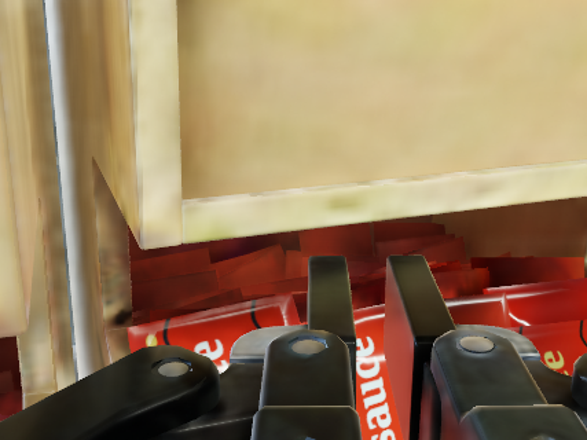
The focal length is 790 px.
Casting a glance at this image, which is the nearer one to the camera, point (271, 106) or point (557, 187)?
point (271, 106)

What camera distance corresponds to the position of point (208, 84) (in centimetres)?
13.5

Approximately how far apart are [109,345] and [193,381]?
11.1 centimetres

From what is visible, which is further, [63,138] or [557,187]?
[63,138]

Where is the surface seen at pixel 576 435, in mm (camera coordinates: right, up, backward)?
(29, -22, -82)

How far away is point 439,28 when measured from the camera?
5.81 inches

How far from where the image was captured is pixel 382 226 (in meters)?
0.341

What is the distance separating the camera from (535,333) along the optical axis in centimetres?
23.9

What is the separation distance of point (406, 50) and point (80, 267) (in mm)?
147

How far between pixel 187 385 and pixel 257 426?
0.019 meters

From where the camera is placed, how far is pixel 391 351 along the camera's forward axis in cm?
14.6

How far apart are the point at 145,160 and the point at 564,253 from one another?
0.604ft

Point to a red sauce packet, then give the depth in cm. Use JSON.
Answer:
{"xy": [525, 307], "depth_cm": 24.5}

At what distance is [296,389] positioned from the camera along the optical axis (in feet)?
0.322

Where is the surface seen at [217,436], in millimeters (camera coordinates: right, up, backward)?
(-10, -28, -103)

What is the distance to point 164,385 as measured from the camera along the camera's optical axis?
10.0 centimetres

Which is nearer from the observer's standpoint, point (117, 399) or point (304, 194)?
point (117, 399)

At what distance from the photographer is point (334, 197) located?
15.0 cm
